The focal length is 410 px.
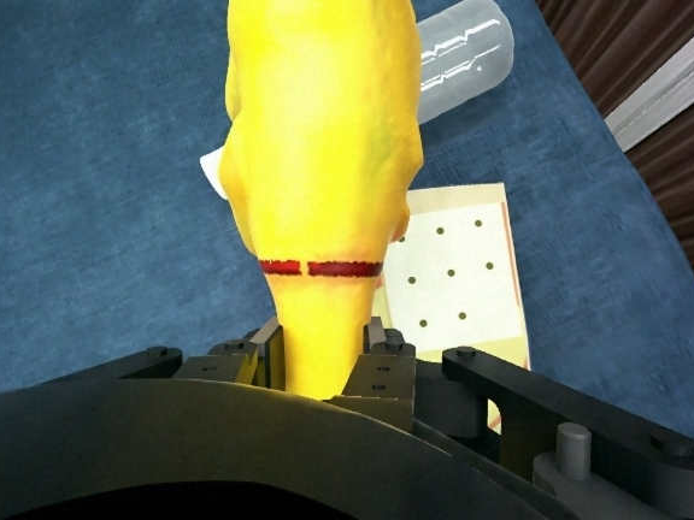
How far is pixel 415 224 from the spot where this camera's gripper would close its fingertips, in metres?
0.133

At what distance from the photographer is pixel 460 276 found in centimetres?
25.3

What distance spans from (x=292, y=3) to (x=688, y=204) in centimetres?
57.9

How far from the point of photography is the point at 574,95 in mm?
325

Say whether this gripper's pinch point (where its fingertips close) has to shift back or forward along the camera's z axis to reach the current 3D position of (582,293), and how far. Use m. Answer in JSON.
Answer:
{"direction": "forward", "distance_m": 0.146}

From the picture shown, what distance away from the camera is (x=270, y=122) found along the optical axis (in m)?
0.124

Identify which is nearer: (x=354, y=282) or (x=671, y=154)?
(x=354, y=282)

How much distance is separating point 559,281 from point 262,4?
270 mm

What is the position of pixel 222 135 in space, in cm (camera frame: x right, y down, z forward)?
(-9.9, -9.9, 33.4)

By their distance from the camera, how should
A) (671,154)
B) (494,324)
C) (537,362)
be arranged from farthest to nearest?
(671,154) → (537,362) → (494,324)

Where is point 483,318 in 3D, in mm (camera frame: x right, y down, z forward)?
(83, 35, 247)

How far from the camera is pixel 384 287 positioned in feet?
0.834

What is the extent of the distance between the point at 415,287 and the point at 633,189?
0.198 m

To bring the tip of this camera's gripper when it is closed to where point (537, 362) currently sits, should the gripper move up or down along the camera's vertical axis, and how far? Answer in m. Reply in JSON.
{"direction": "down", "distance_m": 0.041}

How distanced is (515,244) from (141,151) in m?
0.300

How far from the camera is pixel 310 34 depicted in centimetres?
11.9

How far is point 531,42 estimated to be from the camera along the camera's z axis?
33.7 centimetres

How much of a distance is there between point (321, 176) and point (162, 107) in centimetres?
28.0

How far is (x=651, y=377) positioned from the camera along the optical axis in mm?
284

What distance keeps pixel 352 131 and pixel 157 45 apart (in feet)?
1.038

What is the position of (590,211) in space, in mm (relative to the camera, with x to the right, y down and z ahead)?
(186, -37, 308)

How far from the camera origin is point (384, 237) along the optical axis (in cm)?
13.9

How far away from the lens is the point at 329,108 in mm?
118

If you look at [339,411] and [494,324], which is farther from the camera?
[494,324]

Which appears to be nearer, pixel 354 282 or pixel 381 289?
pixel 354 282

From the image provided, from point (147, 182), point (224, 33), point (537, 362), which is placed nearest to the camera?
point (537, 362)

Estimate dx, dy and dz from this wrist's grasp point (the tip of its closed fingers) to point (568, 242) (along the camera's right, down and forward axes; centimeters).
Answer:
(17.4, -4.5, 15.4)
